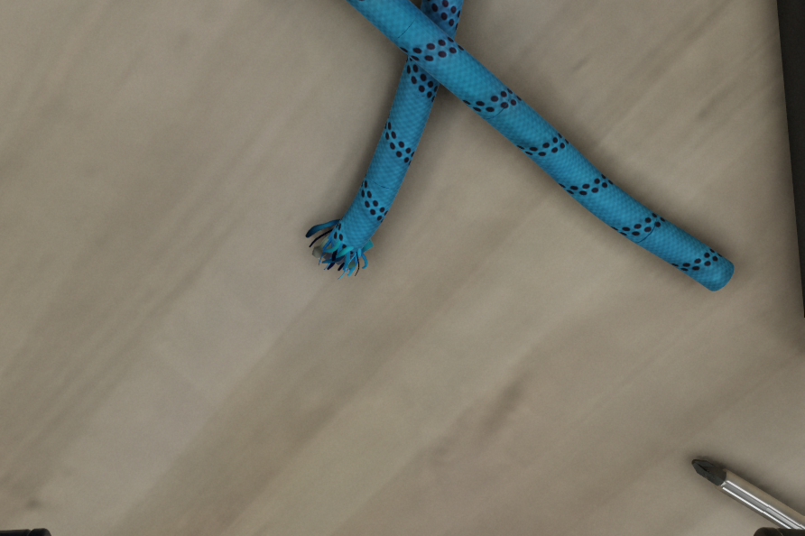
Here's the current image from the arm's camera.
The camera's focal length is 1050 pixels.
In order to align with the orange screwdriver seen at column 709, row 471, should the arm translate left or right?
=> Should be right.
Is the spot at pixel column 685, row 292 less than 0.4 metres from where the fingers end?
=> yes
On which side, left or right, of the fingers is the spot at pixel column 148, row 273?
=> Left.
Guess how far the orange screwdriver seen at column 709, row 471 is from the lens.
=> Roughly 0.448 metres.
